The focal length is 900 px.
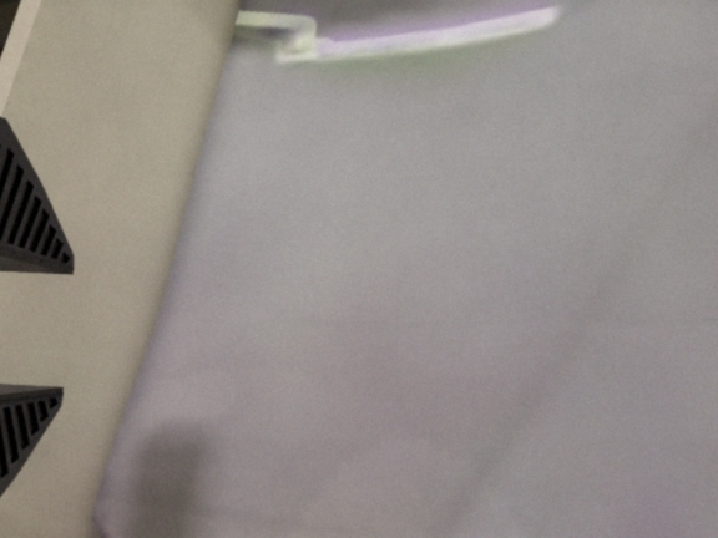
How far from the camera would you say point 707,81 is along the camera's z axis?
330 millimetres

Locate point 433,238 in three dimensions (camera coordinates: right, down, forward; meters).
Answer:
(0.028, -0.012, 0.341)

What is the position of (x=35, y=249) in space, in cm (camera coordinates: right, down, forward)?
(-6.6, -0.4, 18.6)

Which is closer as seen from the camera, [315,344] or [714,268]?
[714,268]

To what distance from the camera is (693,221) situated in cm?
30.4

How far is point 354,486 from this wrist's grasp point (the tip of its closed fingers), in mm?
135

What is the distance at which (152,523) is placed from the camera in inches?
12.36

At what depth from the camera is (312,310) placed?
343 millimetres

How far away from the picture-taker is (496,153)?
0.348 meters

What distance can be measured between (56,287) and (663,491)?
0.680 feet

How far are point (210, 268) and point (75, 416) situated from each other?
0.082 m

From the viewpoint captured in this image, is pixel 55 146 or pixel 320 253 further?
pixel 320 253

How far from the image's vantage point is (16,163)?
0.176 metres

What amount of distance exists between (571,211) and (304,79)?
0.141 metres

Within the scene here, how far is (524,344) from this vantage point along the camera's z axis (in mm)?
305

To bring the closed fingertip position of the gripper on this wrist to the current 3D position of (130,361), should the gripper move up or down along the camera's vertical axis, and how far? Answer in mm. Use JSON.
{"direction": "down", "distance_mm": 22}

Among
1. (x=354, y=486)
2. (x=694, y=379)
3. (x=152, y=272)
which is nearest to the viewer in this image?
(x=694, y=379)

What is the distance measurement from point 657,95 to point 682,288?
0.270 ft

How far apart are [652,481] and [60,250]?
0.579ft

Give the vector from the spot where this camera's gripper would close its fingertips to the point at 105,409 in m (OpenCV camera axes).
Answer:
(-0.013, 0.038, 0.126)

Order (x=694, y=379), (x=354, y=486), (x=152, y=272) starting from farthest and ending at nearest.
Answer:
(x=152, y=272) > (x=354, y=486) > (x=694, y=379)

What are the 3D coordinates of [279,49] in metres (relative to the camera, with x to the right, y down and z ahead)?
(-0.036, -0.101, 0.414)

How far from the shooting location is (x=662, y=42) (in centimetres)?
34.4

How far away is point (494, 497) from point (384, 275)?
0.322ft

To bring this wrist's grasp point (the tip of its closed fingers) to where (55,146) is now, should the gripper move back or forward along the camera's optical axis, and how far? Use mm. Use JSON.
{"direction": "forward", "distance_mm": 113}

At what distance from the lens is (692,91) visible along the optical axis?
0.330m

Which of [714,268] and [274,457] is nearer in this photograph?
[714,268]
